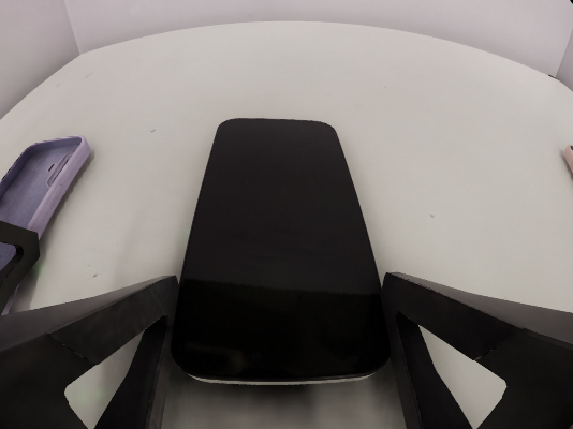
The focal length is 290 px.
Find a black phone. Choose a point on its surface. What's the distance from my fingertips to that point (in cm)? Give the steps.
Where the fingertips would meet: at (282, 295), depth ≈ 9.2 cm
Black phone: at (295, 282), depth ≈ 9.6 cm
Forward = object depth − fingertip depth = 9.6 − 9.2 = 0.4 cm
Right of the fingertips ≈ 0.5 cm
Down from the fingertips ≈ -0.4 cm
Straight-line distance = √(forward² + right² + down²) = √(0.4² + 0.5² + (-0.4)²) = 0.8 cm
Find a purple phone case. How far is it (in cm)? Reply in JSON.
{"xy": [34, 187], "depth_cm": 15.0}
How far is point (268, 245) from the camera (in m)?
0.106
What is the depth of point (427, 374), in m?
0.066
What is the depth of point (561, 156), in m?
0.172
